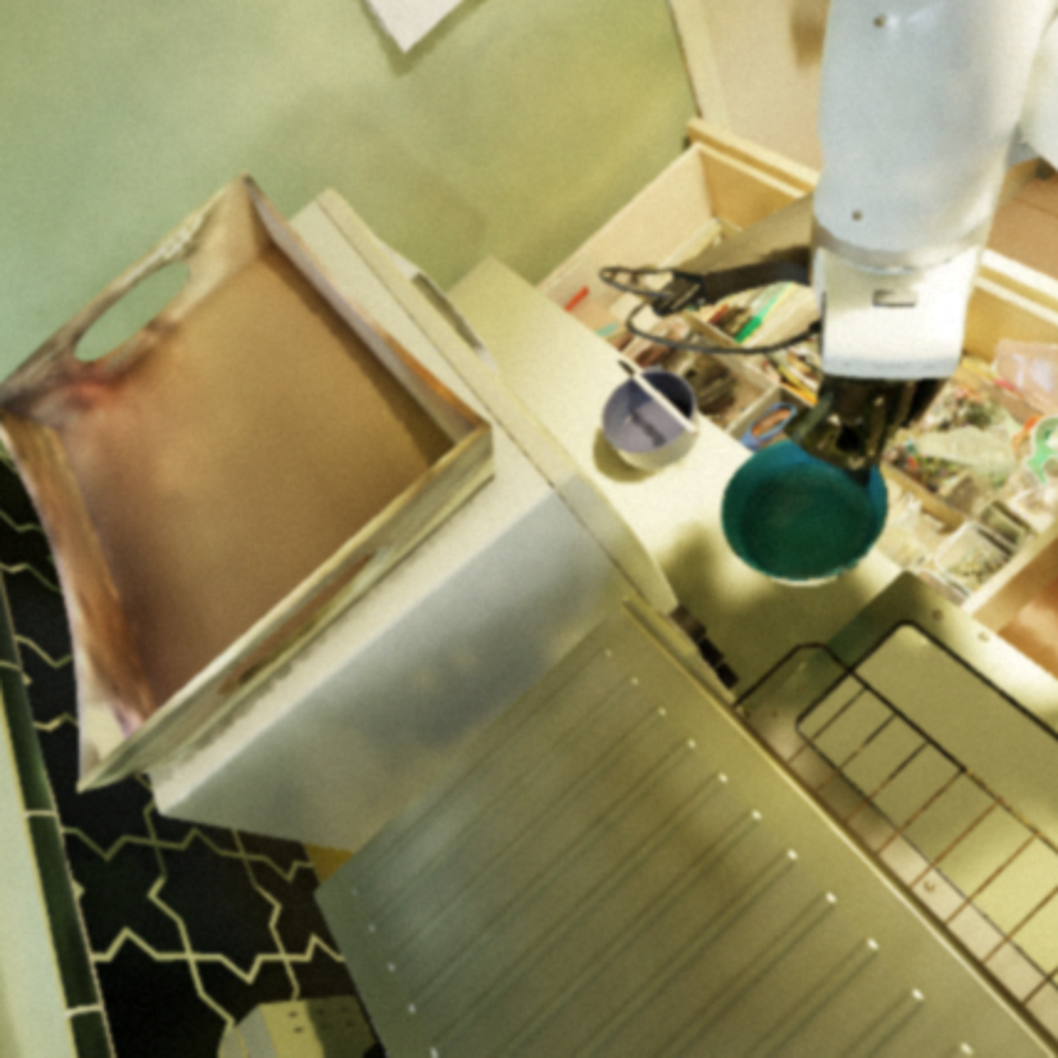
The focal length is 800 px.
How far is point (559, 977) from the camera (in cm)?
47.1
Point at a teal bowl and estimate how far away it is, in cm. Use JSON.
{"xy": [814, 535], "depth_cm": 60.3}
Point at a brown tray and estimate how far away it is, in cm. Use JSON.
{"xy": [201, 473], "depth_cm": 72.7}
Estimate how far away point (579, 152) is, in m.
1.172
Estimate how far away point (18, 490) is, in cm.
93.8
